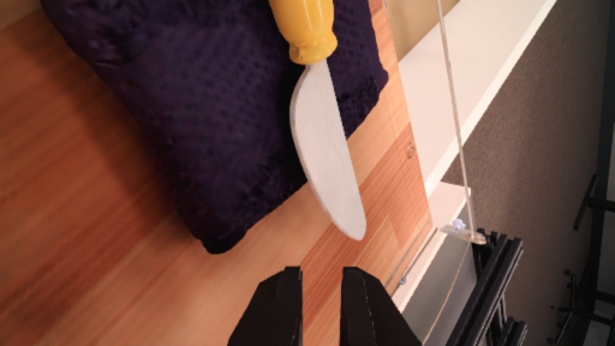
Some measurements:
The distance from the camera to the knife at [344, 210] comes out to 161 mm.
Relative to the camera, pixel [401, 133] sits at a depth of 225 mm.
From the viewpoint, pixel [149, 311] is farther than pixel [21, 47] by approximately 36 mm.
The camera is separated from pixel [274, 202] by 139 mm.
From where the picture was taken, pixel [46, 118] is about 101 mm away.
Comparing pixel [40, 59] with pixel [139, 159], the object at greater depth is pixel [139, 159].
